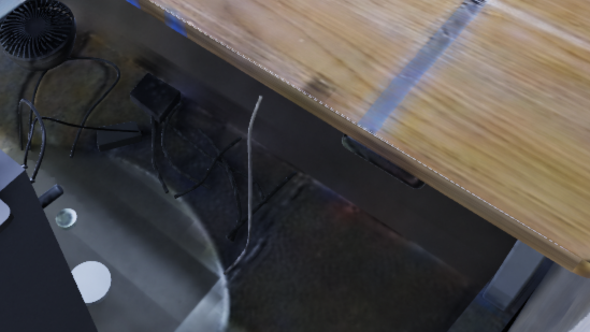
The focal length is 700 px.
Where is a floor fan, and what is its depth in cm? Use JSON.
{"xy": [44, 28], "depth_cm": 183.5}
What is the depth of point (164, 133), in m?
1.685
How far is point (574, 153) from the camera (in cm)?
60.4
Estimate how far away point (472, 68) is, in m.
0.670
